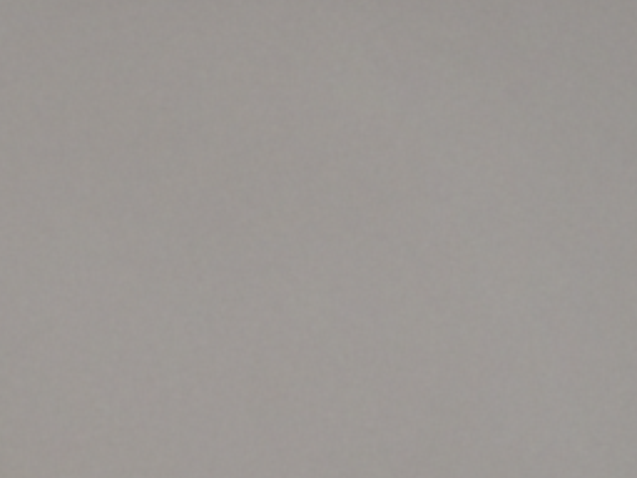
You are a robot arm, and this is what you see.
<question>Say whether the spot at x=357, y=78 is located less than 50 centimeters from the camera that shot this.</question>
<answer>yes</answer>
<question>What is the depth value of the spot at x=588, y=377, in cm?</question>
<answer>~33.2 centimeters</answer>
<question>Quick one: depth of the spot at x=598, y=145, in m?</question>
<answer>~0.372 meters</answer>
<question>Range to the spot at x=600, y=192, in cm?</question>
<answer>~36.3 centimeters</answer>
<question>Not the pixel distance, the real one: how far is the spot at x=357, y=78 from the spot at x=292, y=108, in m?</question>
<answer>~0.021 meters</answer>
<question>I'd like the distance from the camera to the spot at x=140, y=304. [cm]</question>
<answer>~33.8 centimeters</answer>
